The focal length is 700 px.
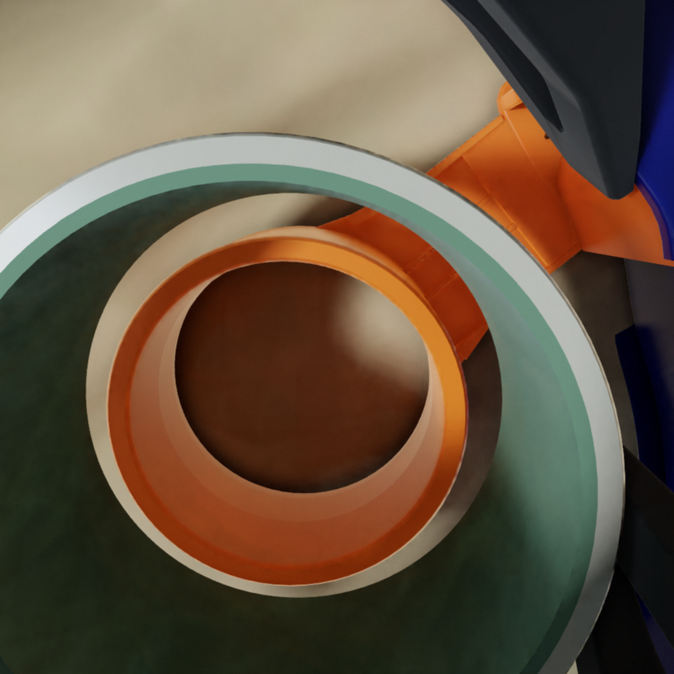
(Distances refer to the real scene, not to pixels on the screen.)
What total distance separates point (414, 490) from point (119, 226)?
3.22 inches

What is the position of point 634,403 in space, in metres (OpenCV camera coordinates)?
(0.074, 0.017, 0.176)

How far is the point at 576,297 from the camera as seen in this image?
17.1cm

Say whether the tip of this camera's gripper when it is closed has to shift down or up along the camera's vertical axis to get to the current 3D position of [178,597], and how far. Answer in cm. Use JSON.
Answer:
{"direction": "down", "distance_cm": 3.1}

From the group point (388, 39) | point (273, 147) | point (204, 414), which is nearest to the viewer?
point (273, 147)

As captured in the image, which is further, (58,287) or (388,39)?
(388,39)

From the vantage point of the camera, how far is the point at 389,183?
0.077 m

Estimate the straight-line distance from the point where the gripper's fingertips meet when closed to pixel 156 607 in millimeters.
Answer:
38

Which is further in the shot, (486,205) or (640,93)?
(486,205)

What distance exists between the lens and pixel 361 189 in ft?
0.252

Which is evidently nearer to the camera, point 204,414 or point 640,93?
point 640,93

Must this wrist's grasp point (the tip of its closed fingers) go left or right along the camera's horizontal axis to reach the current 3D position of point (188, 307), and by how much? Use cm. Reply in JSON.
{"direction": "left", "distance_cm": 2.5}

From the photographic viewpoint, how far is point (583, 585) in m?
0.084

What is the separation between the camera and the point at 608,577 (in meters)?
0.084

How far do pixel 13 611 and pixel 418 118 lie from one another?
12.9cm

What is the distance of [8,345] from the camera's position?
92 mm

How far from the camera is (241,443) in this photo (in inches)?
7.19

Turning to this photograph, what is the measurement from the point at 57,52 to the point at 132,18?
1.9cm

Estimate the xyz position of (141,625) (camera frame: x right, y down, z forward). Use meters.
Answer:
(-0.031, 0.046, 0.113)

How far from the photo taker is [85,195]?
7.8 cm

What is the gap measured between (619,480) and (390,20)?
0.115m

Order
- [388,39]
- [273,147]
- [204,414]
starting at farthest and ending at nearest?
[204,414] → [388,39] → [273,147]

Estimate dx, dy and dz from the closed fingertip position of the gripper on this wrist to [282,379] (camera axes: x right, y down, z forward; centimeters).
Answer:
(-0.5, -0.4, 6.7)

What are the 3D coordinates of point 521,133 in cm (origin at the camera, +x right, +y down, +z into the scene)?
(4.2, -4.6, 16.0)

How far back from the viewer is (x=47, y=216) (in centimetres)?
7.8

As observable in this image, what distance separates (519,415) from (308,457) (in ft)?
0.266
